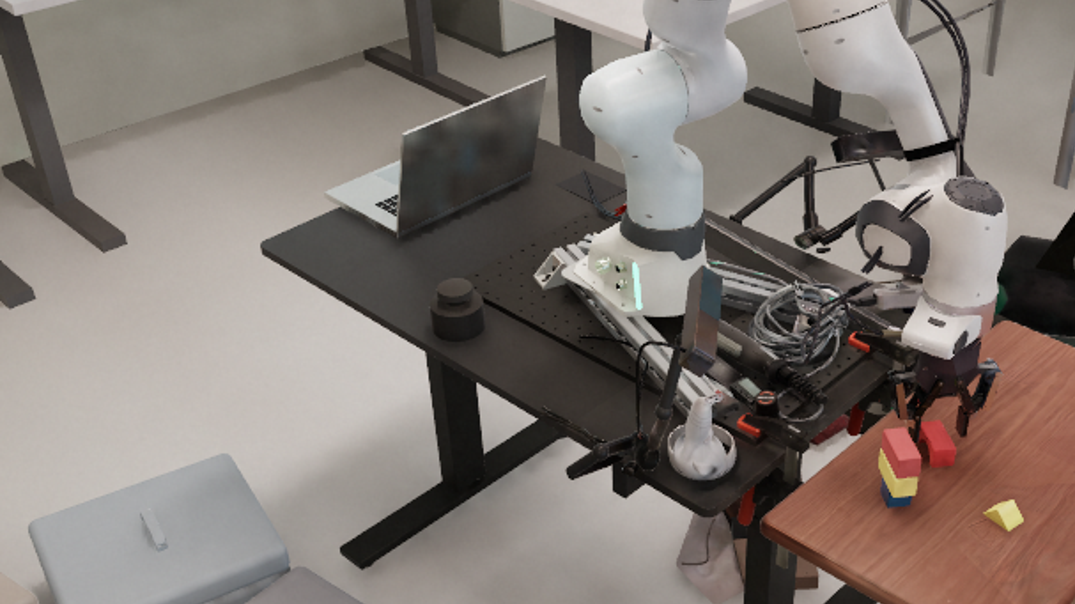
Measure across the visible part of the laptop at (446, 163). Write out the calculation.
Physical span ≈ 37.1 cm
Edges: (347, 210), (539, 120)
Span in the image = √((539 − 347)² + (210 − 120)²) = 212 px
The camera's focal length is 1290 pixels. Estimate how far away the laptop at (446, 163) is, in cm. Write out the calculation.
Distance from the camera = focal length × physical span ÷ span in the image = 1290 × 37.1 ÷ 212 = 225.8 cm
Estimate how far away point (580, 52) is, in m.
3.214
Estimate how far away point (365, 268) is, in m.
2.116
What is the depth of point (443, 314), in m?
1.925
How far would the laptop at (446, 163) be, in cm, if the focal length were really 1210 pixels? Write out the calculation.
Distance from the camera = focal length × physical span ÷ span in the image = 1210 × 37.1 ÷ 212 = 211.8 cm
